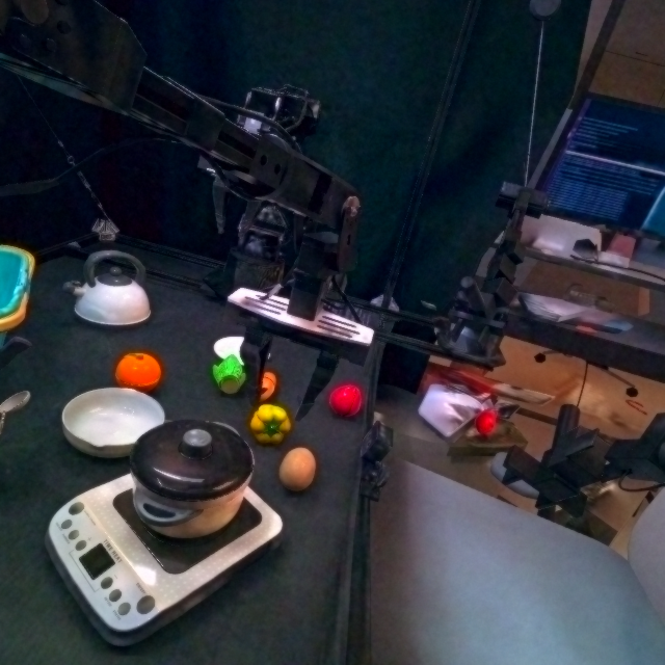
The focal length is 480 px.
**Question:** depth check: the frying pan near <111, 436> vs the round container near <195, 521>, which is farther
**Answer:** frying pan

**Question:** Check whether the distance from the camera to the toy kettle near <98, 304> exceeds 2m. Return a boolean.
**Answer:** false

**Question:** how far away is the yellow bell pepper near <270, 418> from the camera in this shot
[metres] Leave out the unit.
**Answer:** 0.635

**Question:** Please tell me the depth of the spot at <587, 443> as seen from the camera. [metres] Leave out the unit.
**Answer:** 0.460

**Question:** Need depth of the dark pan lid near <175, 471> from the camera. [metres] Leave out the unit.
**Answer:** 0.429

**Question:** How far does the spot at <190, 64> lie from the point of view of this shot? [metres] Leave out the unit.
**Answer:** 1.066

**Question:** More than 1.5m between the camera and the spot at <370, 457>? Return a boolean.
**Answer:** false

